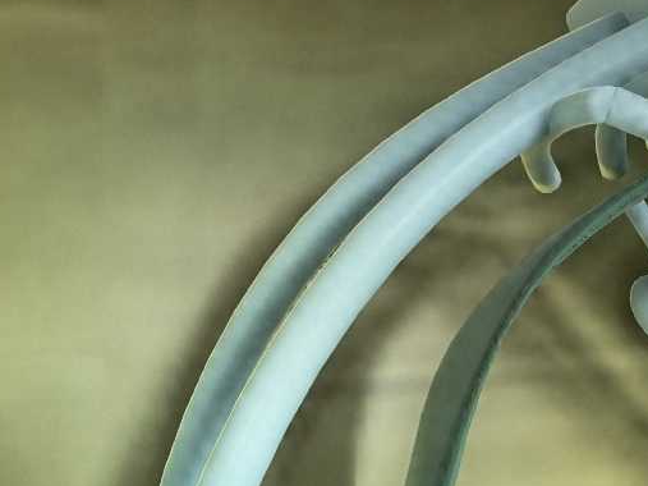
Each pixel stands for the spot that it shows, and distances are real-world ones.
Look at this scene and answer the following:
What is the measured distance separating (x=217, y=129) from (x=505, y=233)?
51 millimetres

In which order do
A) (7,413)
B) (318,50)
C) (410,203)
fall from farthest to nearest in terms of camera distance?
1. (318,50)
2. (7,413)
3. (410,203)

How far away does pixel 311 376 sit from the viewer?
81mm

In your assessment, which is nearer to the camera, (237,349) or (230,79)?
(237,349)

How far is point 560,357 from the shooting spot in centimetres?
14.0

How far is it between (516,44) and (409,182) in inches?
2.96

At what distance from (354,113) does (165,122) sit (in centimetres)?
3.1

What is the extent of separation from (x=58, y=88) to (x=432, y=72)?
6.2 centimetres

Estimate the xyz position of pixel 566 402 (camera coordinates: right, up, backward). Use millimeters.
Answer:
(41, -27, -138)

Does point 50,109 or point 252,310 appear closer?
point 252,310

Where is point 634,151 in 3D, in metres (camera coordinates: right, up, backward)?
(0.056, 0.016, -0.150)

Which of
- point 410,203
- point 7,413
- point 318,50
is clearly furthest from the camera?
point 318,50

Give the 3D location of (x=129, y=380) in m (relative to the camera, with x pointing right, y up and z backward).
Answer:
(-0.029, -0.020, -0.120)

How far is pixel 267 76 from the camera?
0.441ft

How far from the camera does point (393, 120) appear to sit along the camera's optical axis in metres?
0.139

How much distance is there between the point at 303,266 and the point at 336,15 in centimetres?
5.6

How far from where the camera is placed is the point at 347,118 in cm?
13.7

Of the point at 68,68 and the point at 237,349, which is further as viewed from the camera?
the point at 68,68

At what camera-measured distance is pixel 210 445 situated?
0.102m

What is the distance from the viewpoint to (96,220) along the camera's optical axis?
123 millimetres

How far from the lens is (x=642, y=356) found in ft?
0.471

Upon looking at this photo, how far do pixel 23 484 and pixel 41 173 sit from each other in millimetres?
45

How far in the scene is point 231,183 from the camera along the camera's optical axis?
0.425 feet
